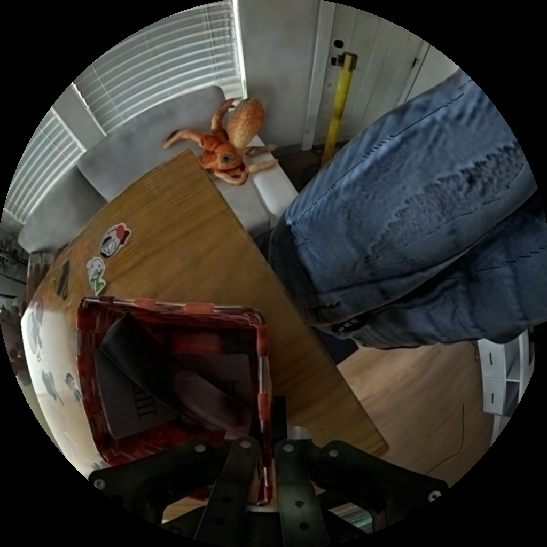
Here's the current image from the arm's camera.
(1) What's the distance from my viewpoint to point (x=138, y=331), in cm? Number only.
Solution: 9.6
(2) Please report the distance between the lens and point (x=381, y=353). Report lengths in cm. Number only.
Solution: 101.3
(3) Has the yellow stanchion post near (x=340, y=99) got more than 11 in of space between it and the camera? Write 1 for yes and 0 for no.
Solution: 1
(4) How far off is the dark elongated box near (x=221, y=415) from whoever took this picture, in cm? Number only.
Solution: 11.2
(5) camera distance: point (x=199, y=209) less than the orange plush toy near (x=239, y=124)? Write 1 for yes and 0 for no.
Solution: 1
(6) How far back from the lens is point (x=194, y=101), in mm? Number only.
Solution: 571
